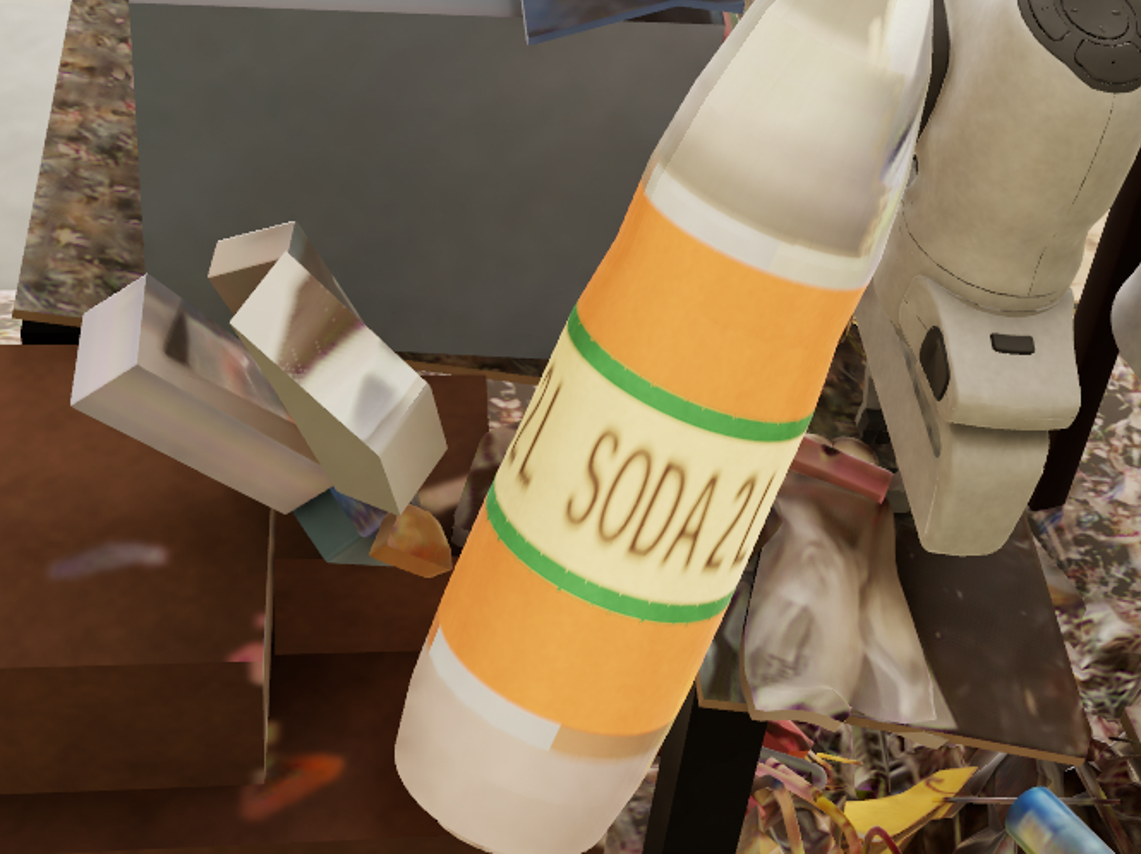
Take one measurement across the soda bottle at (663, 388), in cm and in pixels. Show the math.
Physical size ~ 10.7 cm
Edges: (558, 340), (797, 449)
Size in the image = sqrt((797 - 558)**2 + (449 - 340)**2) = 263 px
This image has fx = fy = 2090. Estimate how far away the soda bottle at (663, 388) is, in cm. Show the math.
Distance from the camera = focal length * physical size / size in the image = 2090 * 10.7 / 263 = 85.0 cm
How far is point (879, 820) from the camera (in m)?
1.46
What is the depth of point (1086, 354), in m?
1.74
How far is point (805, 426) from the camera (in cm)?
85.8
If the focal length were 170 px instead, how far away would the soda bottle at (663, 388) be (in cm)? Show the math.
Distance from the camera = focal length * physical size / size in the image = 170 * 10.7 / 263 = 6.9 cm
